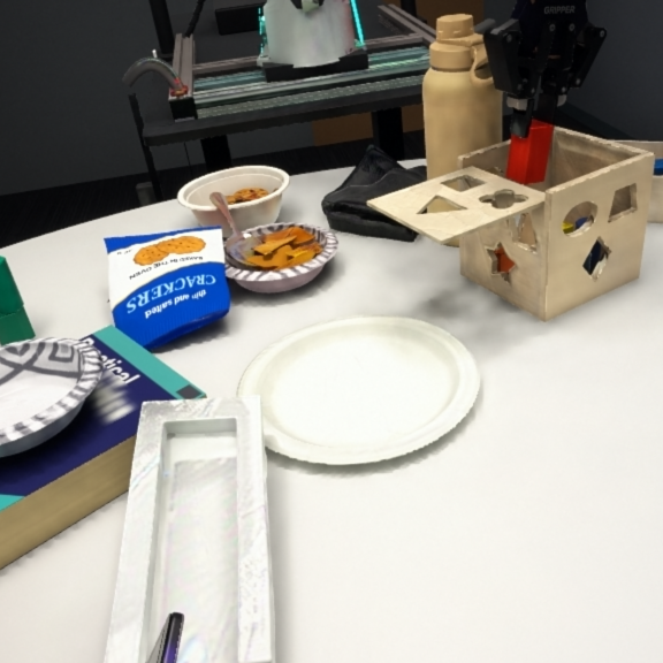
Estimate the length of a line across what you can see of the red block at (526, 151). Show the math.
Physical size ≈ 3.9 cm
Endpoints: (509, 148), (548, 155)
Size in pixels = sqrt((548 - 509)^2 + (155 - 148)^2) = 40 px
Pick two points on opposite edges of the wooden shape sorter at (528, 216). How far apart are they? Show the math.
Physical size ≈ 19.5 cm
Endpoints: (494, 144), (572, 309)
Size in pixels = sqrt((572 - 494)^2 + (309 - 144)^2) = 183 px
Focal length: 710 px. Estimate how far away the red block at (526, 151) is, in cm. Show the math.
Distance from the camera = focal length * physical size / size in pixels = 710 * 3.9 / 40 = 69.2 cm
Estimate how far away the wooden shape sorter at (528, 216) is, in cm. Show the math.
Distance from the camera = focal length * physical size / size in pixels = 710 * 19.5 / 183 = 75.7 cm
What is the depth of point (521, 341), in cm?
69.8
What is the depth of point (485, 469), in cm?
55.7
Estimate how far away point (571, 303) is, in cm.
73.1
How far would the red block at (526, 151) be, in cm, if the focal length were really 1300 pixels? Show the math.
Distance from the camera = focal length * physical size / size in pixels = 1300 * 3.9 / 40 = 126.8 cm
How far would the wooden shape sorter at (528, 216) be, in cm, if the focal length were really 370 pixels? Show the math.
Distance from the camera = focal length * physical size / size in pixels = 370 * 19.5 / 183 = 39.4 cm
